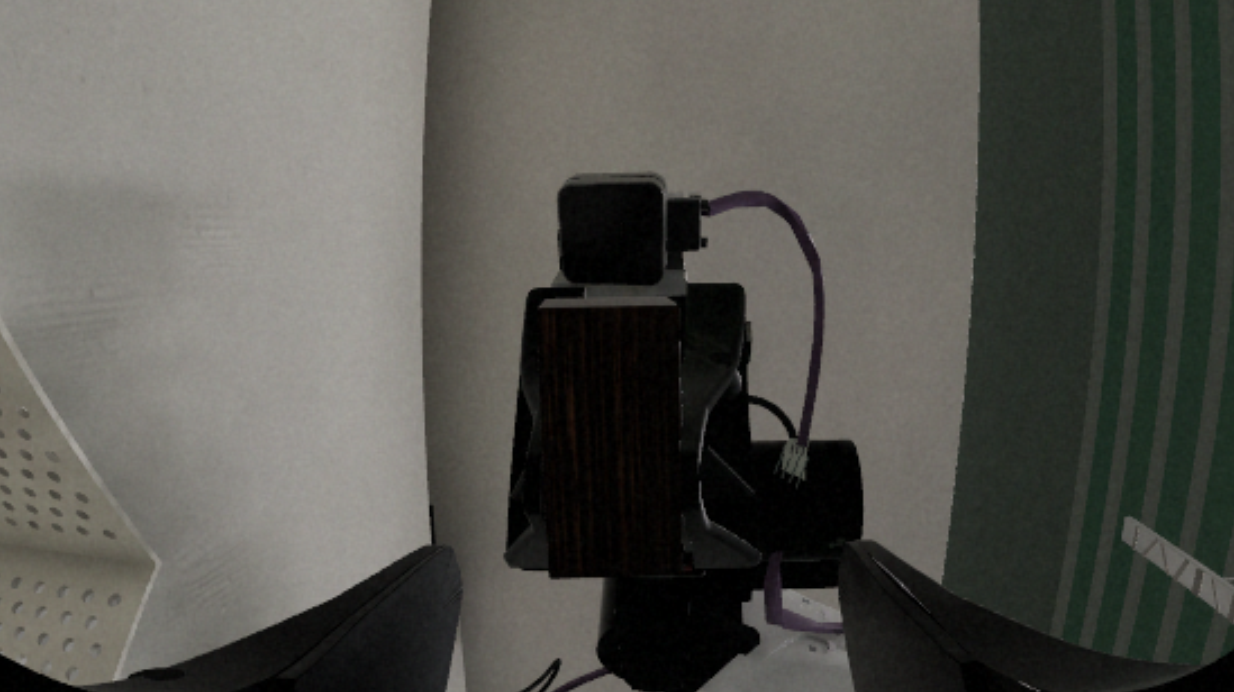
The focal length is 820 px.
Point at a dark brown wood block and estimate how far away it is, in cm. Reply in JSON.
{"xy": [621, 475], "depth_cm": 17.1}
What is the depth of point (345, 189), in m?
0.525
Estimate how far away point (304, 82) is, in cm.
44.3
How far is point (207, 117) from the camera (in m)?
0.339
